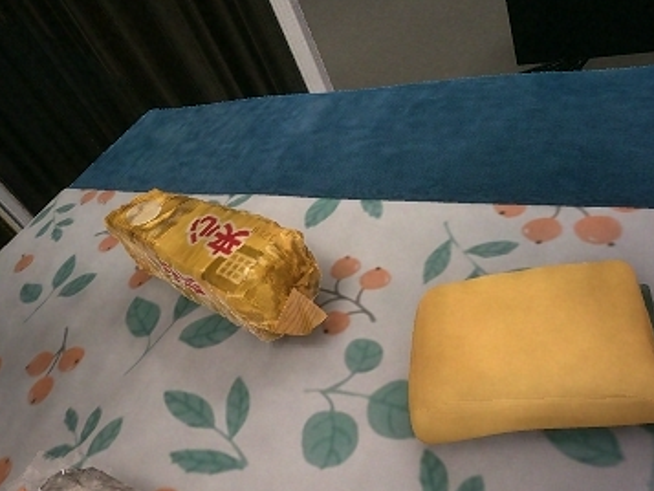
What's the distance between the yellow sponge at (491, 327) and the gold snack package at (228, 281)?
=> 14.1 cm
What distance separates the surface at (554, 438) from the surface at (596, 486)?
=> 2.3 cm
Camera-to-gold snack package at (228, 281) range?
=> 30.7 cm
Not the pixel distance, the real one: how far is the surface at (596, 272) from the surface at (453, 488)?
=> 11.0 cm
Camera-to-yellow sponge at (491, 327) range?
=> 24.0 cm
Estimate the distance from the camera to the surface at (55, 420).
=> 34.9 cm
